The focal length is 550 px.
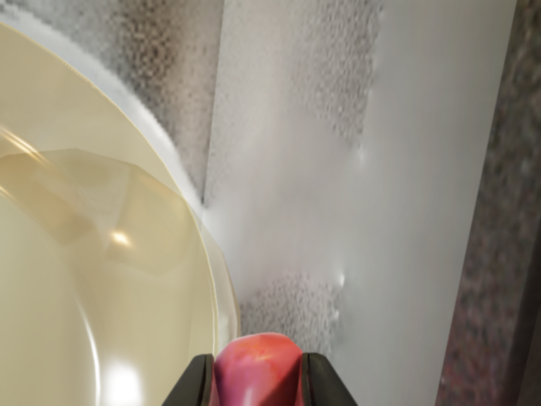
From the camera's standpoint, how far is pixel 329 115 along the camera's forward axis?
165mm

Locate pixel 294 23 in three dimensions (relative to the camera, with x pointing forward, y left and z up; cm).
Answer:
(17.6, -0.8, 5.7)

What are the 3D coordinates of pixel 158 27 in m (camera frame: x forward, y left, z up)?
(0.174, 0.035, 0.055)

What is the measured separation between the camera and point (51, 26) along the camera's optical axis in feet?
0.547

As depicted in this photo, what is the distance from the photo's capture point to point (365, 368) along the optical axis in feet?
0.475

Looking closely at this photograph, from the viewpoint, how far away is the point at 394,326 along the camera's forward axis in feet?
0.442

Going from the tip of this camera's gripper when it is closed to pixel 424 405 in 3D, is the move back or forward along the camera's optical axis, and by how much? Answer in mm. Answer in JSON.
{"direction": "forward", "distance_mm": 26}

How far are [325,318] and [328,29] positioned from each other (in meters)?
0.087

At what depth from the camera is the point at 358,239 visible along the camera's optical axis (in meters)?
0.150

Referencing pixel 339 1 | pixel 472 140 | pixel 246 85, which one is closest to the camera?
pixel 472 140

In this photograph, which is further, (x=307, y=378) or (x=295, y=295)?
(x=295, y=295)

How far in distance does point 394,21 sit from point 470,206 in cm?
5.3

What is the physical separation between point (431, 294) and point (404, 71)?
53 millimetres

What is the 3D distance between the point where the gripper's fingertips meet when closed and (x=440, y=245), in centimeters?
5.2

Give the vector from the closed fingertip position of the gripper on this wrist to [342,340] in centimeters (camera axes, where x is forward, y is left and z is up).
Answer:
(5.7, -2.3, -0.6)

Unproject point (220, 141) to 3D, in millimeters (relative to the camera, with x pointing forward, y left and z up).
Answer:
(187, 17, 21)

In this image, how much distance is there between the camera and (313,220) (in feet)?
0.565

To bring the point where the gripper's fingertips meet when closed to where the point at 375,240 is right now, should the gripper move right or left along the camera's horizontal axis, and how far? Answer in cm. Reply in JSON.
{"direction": "right", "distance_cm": 3.0}

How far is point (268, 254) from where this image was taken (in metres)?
0.190

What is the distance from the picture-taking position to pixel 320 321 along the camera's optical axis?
16.7 cm

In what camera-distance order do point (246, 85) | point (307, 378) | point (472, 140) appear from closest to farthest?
point (307, 378) → point (472, 140) → point (246, 85)

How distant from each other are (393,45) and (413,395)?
0.085m

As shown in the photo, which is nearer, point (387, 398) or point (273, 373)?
point (273, 373)

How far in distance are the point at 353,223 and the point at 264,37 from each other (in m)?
0.070

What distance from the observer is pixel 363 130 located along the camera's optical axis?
0.149 metres

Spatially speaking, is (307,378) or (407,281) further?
(407,281)
